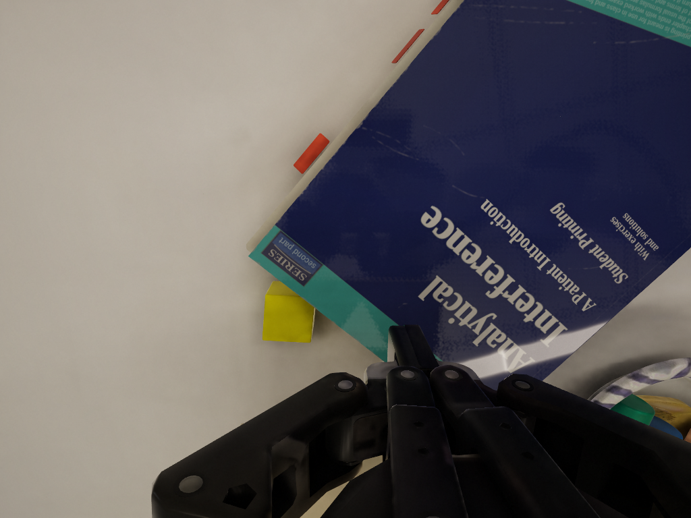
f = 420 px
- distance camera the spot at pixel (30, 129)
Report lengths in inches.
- 9.6 in
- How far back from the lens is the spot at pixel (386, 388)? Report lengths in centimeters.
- 12.2 cm
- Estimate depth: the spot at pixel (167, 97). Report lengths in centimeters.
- 24.1 cm
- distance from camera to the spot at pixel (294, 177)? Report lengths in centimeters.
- 25.5 cm
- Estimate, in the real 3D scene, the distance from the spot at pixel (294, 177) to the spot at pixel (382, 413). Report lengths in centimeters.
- 17.3 cm
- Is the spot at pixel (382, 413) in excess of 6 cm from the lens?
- Yes
